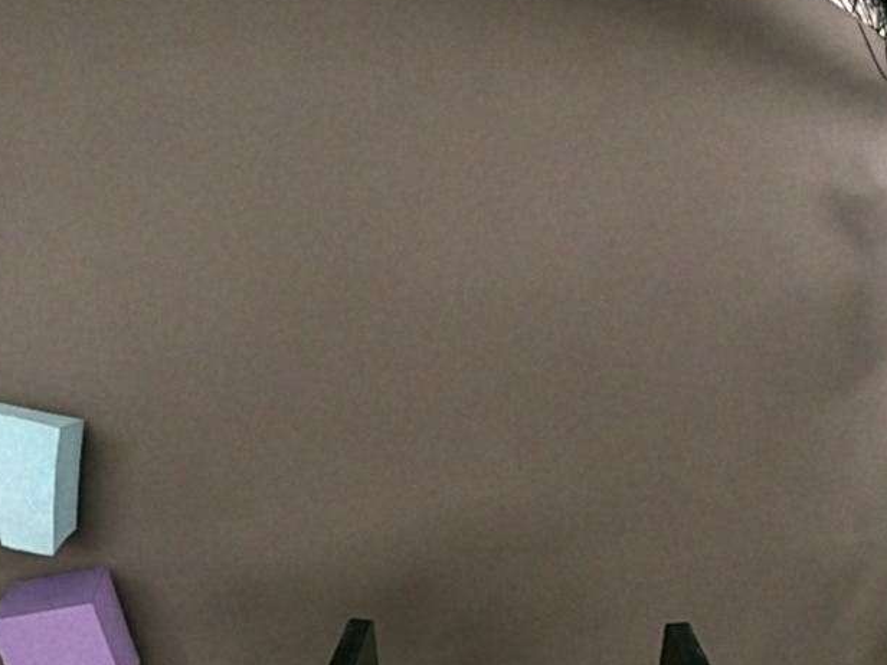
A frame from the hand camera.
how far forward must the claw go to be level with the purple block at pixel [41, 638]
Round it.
0.01 m
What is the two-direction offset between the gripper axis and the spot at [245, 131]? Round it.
Left by 0.16 m and up by 0.20 m
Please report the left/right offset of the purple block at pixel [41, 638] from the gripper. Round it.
Left by 0.21 m
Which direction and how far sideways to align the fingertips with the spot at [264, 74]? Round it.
Left by 0.16 m
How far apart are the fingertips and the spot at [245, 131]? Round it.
0.31 m
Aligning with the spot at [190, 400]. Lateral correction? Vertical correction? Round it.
Left by 0.18 m and up by 0.04 m
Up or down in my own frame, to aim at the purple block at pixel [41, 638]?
Down
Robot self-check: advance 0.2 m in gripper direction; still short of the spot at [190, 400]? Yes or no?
No
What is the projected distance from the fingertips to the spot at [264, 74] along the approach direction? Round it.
0.18 m
